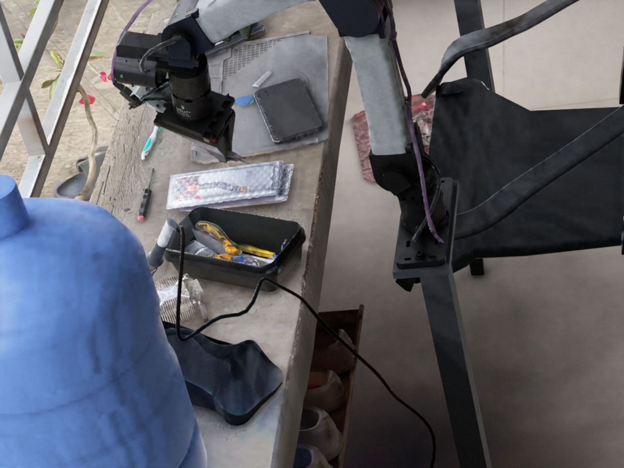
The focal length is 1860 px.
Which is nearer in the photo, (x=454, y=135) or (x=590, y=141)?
(x=590, y=141)

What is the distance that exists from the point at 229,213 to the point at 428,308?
0.325m

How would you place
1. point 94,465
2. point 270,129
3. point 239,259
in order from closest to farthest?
point 94,465, point 239,259, point 270,129

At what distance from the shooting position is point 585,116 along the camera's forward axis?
3.182 meters

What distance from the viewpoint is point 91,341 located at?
2086 mm

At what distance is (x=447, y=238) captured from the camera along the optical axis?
2.627 m

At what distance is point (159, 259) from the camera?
8.376 ft

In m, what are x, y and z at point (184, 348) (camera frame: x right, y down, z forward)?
(-0.169, 0.153, 2.472)

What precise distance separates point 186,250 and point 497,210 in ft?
1.546

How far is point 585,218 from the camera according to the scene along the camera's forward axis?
295.4 centimetres

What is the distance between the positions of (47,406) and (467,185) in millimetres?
1116

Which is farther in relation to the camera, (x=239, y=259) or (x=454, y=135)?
(x=454, y=135)

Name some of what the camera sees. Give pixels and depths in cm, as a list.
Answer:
- black rounded rectangular slab [301,112]: 298.6 cm
- potted plant [88,101]: 351.4 cm
- bubble wrapped packet [263,183]: 282.0 cm
- silver heatsink [189,290]: 261.8 cm

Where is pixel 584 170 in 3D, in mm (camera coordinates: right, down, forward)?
(447, -104, 3057)

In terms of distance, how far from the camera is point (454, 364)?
110.34 inches

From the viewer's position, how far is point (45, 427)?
6.980ft

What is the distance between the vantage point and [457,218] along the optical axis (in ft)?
9.297

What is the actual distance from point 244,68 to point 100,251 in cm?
108.1
